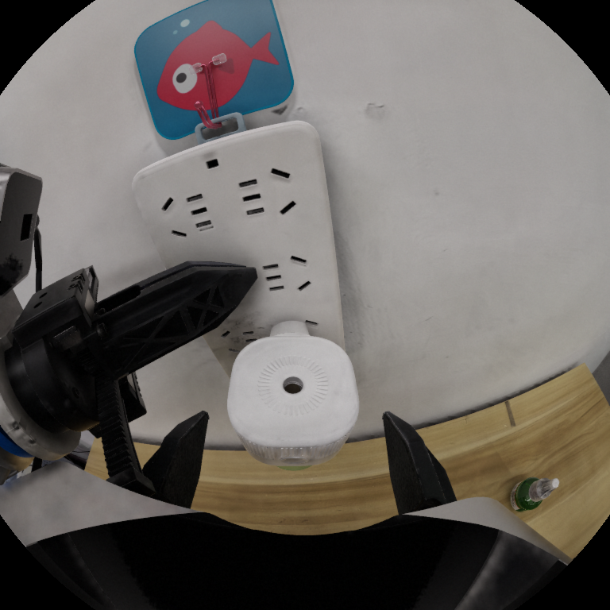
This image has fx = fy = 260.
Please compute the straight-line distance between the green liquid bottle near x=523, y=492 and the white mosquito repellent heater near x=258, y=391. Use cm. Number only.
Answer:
34.5
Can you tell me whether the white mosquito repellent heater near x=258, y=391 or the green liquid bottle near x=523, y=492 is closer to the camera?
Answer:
white mosquito repellent heater
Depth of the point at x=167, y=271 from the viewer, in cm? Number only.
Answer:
9.8
